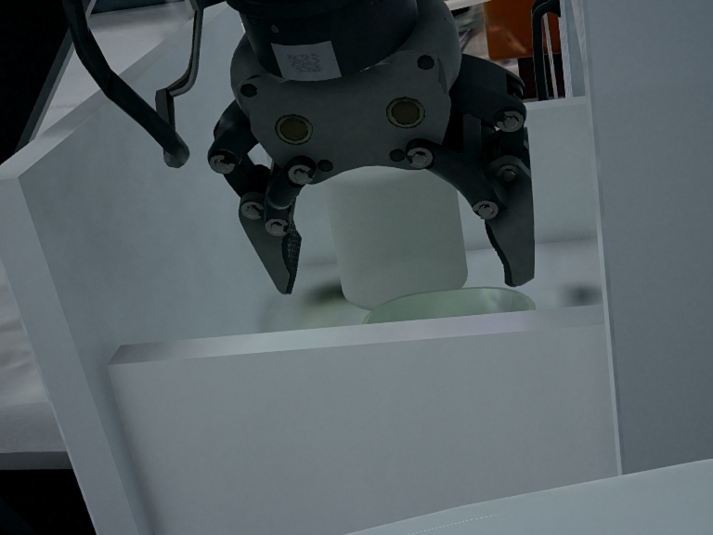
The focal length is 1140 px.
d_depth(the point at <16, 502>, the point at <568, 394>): 42.9 centimetres
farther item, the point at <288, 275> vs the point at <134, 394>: the point at <288, 275>
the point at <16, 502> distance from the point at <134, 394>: 45.3 centimetres
